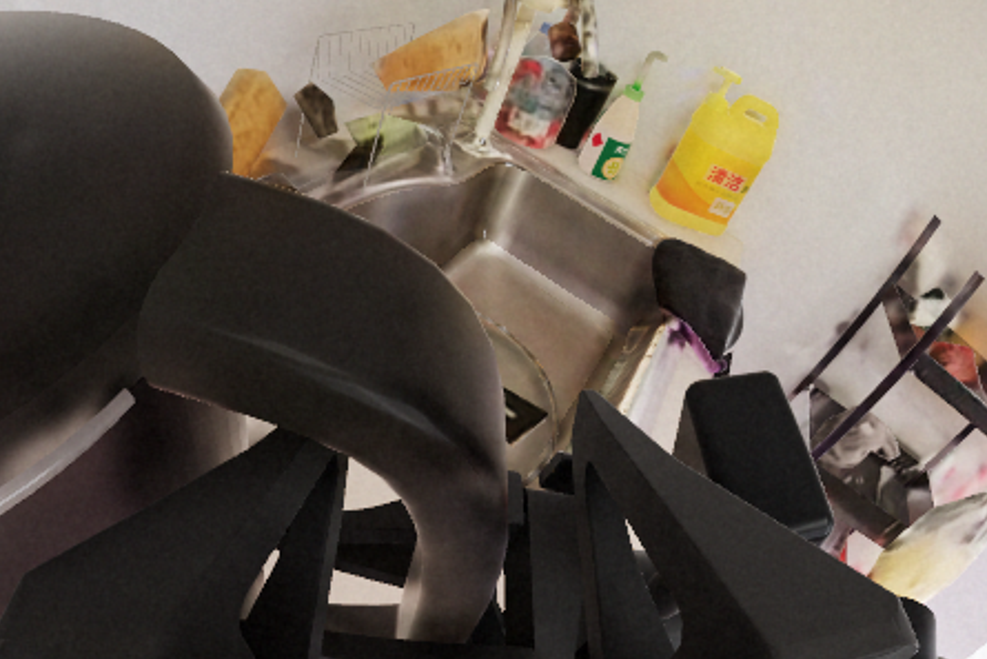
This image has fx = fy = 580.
Say whether point column 7, row 18 is left of the gripper. Yes or no?
yes

Say whether point column 535, row 500 is left of the gripper. Yes or no?
no

Say whether point column 355, row 535 is left of the gripper. Yes or no?
yes

How far to go forward till I'm level with point column 7, row 18 in metres? Leave out the unit.
0.023

